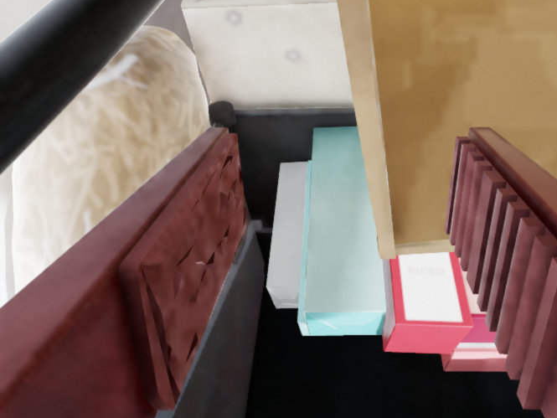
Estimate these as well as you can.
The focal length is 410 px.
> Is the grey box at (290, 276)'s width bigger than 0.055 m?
No.
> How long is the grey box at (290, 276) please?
0.155 m.
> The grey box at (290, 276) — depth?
0.366 m.
